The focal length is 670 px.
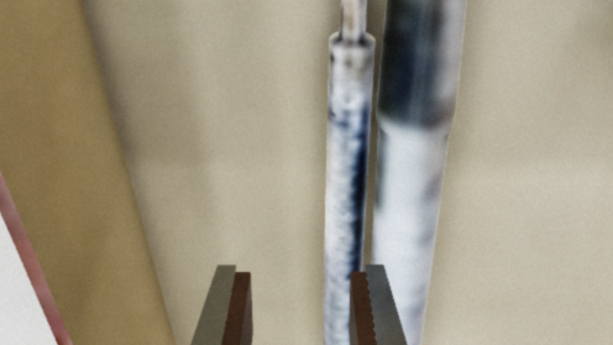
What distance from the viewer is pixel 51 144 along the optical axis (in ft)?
0.427

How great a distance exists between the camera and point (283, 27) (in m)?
0.164

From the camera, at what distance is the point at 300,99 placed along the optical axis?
176 millimetres

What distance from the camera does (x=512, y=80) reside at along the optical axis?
6.77 inches

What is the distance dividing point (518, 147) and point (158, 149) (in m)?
0.099

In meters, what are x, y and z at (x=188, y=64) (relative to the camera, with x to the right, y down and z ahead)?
(-0.030, -0.027, 0.170)

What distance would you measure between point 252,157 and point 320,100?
26 millimetres

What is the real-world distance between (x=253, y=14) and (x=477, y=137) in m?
0.069

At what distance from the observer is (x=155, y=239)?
8.14 inches

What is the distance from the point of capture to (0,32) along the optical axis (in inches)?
4.36

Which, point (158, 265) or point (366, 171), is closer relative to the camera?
point (366, 171)

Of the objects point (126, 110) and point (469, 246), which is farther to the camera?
point (469, 246)

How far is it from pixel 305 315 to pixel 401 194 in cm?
7.4

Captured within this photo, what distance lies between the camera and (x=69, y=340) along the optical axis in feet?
0.433

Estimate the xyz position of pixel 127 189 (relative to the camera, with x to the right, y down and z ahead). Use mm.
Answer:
(-50, 5, 188)

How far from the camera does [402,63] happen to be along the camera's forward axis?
0.150 meters

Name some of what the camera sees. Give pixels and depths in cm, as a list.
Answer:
- pen [360, 57]: 15.6 cm

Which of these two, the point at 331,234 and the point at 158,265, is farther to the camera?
the point at 158,265
